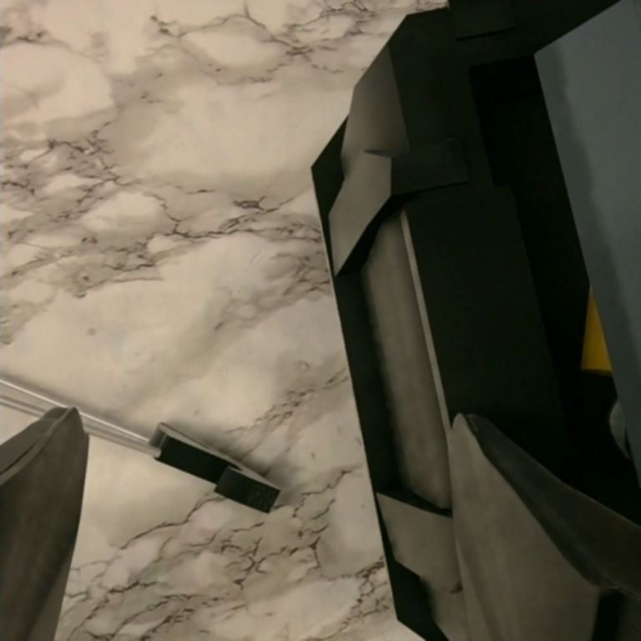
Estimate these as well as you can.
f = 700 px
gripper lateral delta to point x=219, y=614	4.1 cm left
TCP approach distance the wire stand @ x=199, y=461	8.9 cm
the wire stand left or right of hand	left
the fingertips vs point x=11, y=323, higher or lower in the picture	lower
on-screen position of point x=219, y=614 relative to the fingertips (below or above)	below
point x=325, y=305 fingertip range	23.8 cm
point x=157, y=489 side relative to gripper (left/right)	left
